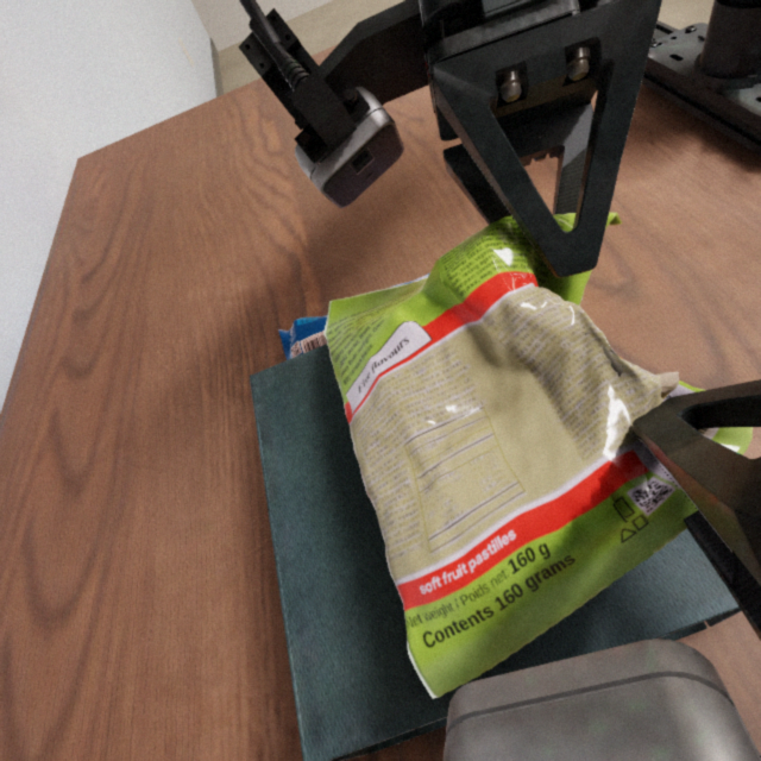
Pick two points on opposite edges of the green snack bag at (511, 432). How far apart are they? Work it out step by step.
Actual size: about 12.5 cm
Opposite edges: (432, 268), (592, 598)
Apparent size = sqrt((592 - 432)^2 + (598 - 268)^2) = 367 px
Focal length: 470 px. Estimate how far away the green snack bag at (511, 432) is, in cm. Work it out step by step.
Depth = focal length * actual size / apparent size = 470 * 12.5 / 367 = 16.0 cm
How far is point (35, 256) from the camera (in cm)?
66.4
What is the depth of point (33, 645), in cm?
32.5
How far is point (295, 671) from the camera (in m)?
0.197
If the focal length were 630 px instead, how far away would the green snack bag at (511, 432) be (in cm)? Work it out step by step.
Depth = focal length * actual size / apparent size = 630 * 12.5 / 367 = 21.5 cm
